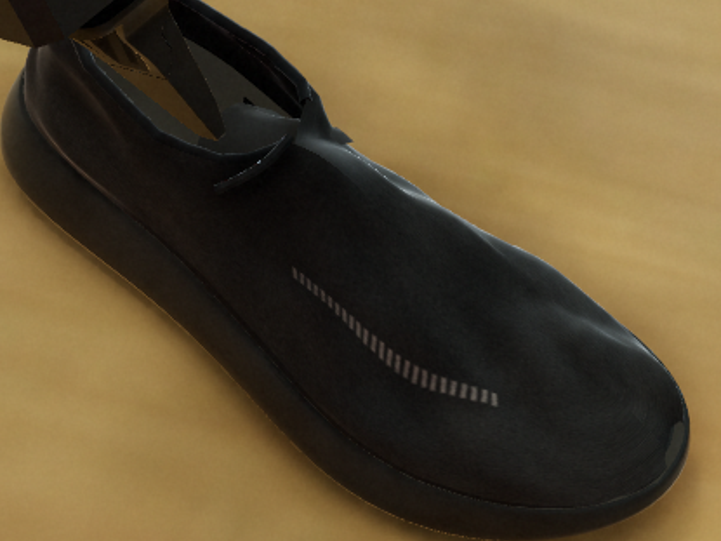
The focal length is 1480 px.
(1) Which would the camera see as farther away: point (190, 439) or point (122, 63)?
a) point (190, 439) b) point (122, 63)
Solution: a
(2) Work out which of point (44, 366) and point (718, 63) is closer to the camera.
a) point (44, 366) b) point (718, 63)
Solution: a
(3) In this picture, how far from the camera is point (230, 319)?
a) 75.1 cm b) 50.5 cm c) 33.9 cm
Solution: b
